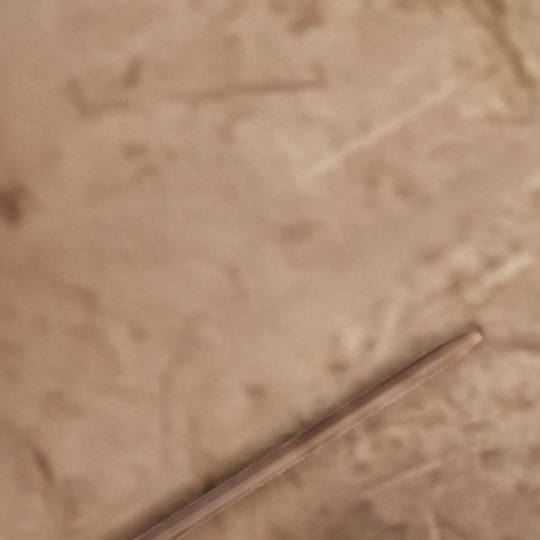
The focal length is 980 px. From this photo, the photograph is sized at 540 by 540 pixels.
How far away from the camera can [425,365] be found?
1.015ft

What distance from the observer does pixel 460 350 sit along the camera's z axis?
30.9 cm

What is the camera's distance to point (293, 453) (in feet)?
1.026

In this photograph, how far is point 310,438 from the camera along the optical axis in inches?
12.30

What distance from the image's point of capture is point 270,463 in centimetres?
31.4

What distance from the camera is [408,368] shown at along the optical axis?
311 mm

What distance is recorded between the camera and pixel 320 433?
1.024ft
